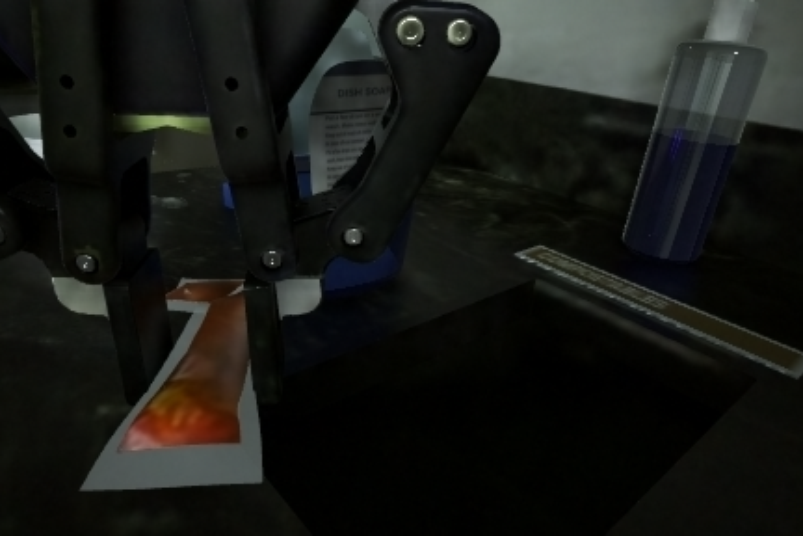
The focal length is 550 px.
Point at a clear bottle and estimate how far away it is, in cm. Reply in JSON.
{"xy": [696, 129], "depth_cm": 37.3}
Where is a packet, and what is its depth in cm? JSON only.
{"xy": [190, 417], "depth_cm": 13.0}
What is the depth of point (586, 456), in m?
0.436
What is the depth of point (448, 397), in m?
0.456
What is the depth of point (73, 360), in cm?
25.0
